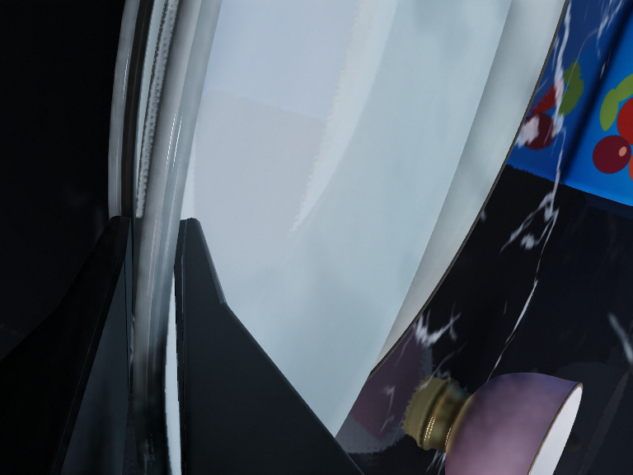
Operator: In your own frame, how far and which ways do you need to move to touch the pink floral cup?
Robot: right 151 millimeters; down 228 millimeters; forward 253 millimeters
